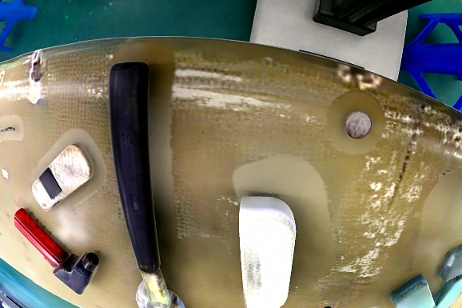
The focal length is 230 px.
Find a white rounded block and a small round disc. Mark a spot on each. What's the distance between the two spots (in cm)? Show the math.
White rounded block: pixel (264, 216), depth ~ 11.2 cm
Small round disc: pixel (354, 127), depth ~ 11.4 cm
Gap across the image ~ 6.8 cm
Depth gap = 11.4 - 11.2 = 0.2 cm
Distance = sqrt(gap across the image**2 + depth gap**2) = sqrt(6.8**2 + 0.2**2) = 6.8 cm
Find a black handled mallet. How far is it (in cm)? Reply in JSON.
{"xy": [134, 91], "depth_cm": 9.2}
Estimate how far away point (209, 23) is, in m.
0.678
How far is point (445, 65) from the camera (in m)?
0.444
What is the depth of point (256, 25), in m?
0.525
